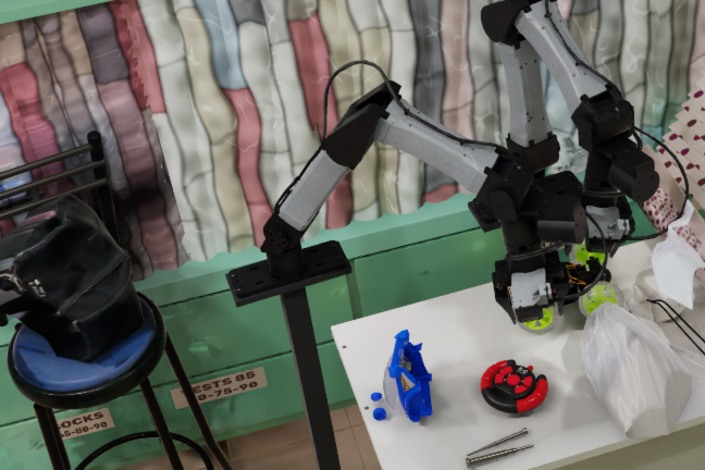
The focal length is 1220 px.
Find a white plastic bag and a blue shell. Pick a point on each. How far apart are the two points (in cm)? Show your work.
White plastic bag: at (656, 404), depth ≈ 177.8 cm
Blue shell: at (413, 399), depth ≈ 181.2 cm
Difference across the image ≈ 35.4 cm
Depth difference = 181.2 − 177.8 = 3.4 cm
Distance = √(difference across the image² + depth difference²) = √(35.4² + 3.4²) = 35.6 cm
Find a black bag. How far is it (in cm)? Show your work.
Pixel: (48, 288)
Opposite edges: (17, 225), (116, 344)
Apparent size = √((116 − 17)² + (344 − 225)²) = 155 px
Physical size ≈ 31.8 cm
Depth = focal length × physical size / apparent size = 1220 × 31.8 / 155 = 250.3 cm
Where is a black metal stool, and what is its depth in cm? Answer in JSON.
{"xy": [64, 391], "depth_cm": 234.8}
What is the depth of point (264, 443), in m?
3.125
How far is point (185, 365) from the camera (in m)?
2.938
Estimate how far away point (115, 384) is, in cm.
235.3
